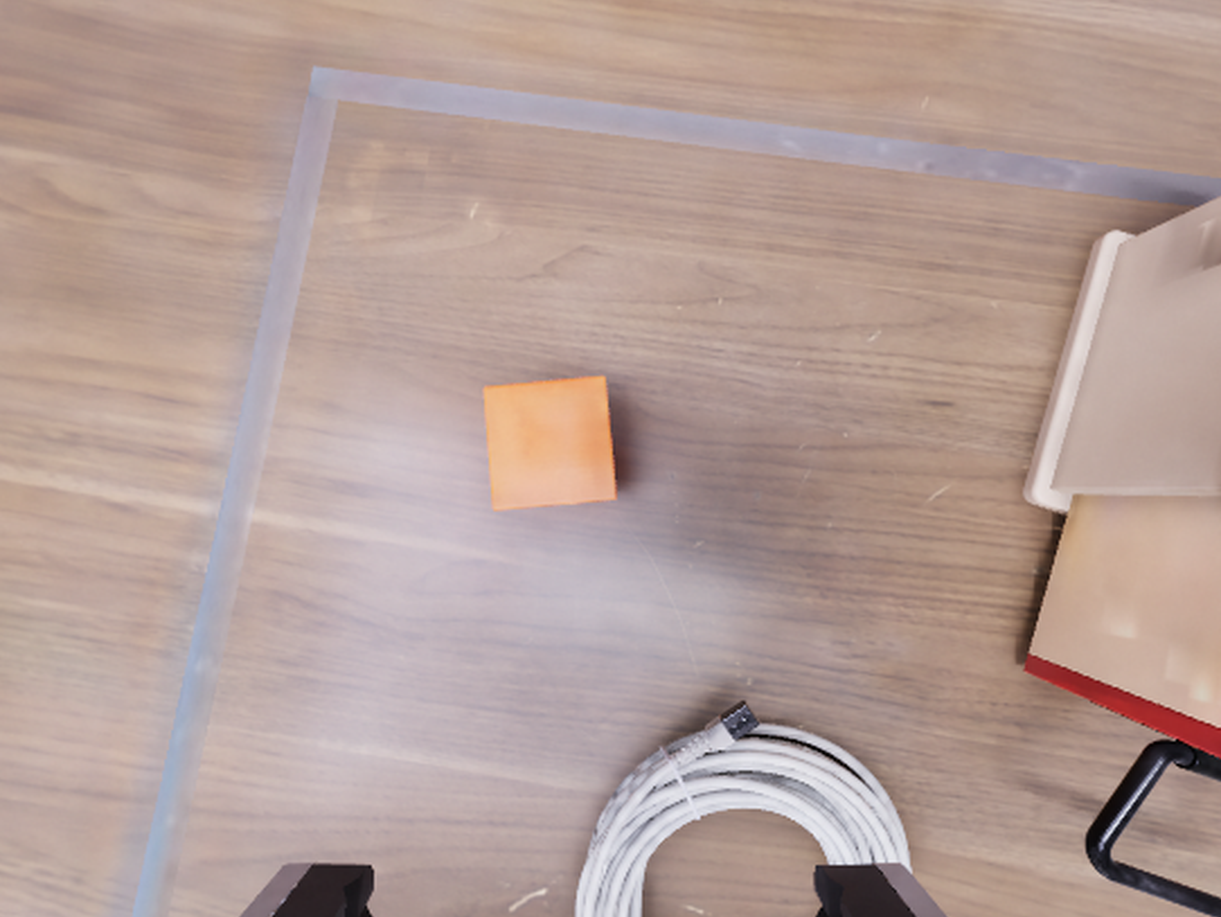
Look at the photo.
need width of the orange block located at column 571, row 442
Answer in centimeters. 5.2 centimeters
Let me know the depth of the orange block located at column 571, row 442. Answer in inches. 9.0 inches
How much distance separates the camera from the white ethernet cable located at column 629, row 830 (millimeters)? 248 millimeters
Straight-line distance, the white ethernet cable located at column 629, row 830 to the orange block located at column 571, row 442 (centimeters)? 18.3 centimeters
